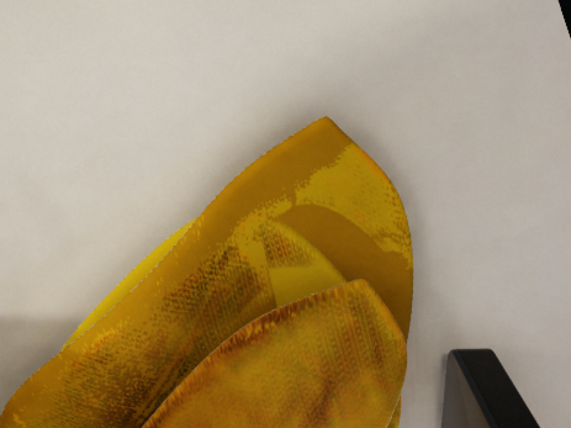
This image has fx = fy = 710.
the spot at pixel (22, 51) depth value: 11 cm
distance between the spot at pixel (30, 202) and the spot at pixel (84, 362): 3 cm
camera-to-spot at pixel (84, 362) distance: 12 cm
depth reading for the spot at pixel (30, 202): 12 cm
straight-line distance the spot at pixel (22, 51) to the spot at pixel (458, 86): 7 cm
